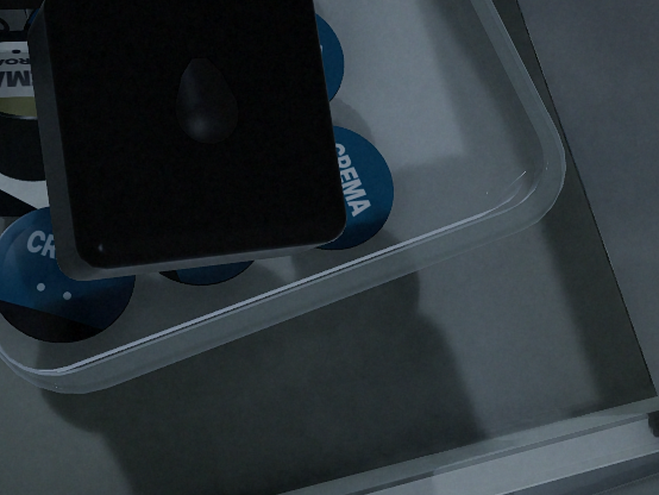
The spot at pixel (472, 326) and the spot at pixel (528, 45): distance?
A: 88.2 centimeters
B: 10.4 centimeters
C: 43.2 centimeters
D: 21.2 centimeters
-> B: 10.4 centimeters
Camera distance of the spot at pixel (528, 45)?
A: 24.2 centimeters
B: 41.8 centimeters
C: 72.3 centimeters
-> B: 41.8 centimeters
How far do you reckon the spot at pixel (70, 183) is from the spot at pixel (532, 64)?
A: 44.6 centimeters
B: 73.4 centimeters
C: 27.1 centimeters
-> C: 27.1 centimeters
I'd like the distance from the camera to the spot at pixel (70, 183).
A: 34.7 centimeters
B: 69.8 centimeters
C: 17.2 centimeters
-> C: 17.2 centimeters
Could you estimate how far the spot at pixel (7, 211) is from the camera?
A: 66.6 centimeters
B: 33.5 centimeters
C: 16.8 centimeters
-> B: 33.5 centimeters
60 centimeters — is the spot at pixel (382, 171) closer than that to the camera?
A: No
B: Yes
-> B: Yes
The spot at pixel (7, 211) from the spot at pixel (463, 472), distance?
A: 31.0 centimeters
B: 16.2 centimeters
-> B: 16.2 centimeters
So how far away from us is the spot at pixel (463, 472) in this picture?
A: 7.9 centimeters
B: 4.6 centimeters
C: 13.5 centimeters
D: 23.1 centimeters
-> D: 23.1 centimeters
